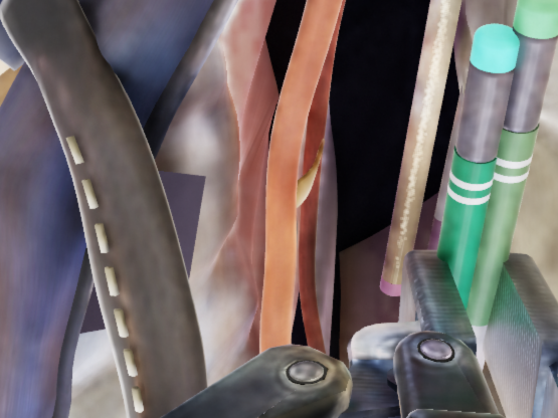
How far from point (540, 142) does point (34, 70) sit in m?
0.18

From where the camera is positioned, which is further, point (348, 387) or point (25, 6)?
point (25, 6)

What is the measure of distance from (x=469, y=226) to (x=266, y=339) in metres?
0.12

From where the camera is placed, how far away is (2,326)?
0.577 feet

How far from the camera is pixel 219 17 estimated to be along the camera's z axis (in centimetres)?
14.0

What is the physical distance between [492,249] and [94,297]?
105mm

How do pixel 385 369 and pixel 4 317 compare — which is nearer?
pixel 385 369

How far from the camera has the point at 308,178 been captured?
254 mm

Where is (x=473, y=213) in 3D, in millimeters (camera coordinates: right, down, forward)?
(33, 1, 153)

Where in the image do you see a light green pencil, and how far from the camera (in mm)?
[544, 20], 130 mm

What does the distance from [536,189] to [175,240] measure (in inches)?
6.54

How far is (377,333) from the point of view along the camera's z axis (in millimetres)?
141

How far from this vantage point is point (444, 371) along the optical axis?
121 mm

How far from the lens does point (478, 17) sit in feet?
0.83

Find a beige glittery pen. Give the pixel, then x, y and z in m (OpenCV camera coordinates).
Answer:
(410, 209), at (0.047, 0.000, 0.321)

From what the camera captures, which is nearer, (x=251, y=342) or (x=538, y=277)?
(x=538, y=277)

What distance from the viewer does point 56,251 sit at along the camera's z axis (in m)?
0.17

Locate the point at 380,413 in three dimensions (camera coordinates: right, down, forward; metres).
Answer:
(0.014, 0.027, 0.120)

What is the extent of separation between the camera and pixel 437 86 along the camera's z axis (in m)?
0.30
